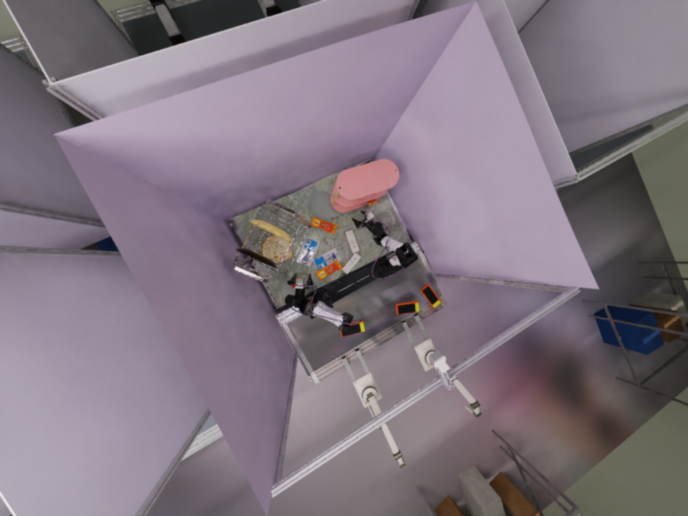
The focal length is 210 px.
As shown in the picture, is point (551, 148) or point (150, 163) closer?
point (150, 163)

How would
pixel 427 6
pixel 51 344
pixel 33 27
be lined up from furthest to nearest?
pixel 427 6
pixel 51 344
pixel 33 27

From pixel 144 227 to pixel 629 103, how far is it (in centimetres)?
269.0

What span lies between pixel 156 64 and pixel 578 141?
261.4 cm

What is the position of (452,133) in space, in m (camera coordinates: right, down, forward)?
(0.495, -0.569, 0.980)

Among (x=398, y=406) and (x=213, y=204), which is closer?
(x=398, y=406)

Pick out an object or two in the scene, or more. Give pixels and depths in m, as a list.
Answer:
- blue razor pack (310, 247): 1.553 m
- silver metal dish rack (275, 203): 1.084 m

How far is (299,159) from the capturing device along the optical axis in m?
1.170

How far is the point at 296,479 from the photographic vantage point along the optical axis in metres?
0.628

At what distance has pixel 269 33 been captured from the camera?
27.38 inches

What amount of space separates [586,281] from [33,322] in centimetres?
194.3

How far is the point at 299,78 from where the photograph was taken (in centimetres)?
66.3

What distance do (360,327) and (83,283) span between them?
4.898ft

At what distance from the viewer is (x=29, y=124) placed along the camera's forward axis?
1090 mm

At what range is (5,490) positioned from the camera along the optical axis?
540mm

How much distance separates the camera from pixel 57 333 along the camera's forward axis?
78.9cm

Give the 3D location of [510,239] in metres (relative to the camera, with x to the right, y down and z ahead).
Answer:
(0.744, -0.083, 0.961)

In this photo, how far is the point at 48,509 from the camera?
58.6 centimetres
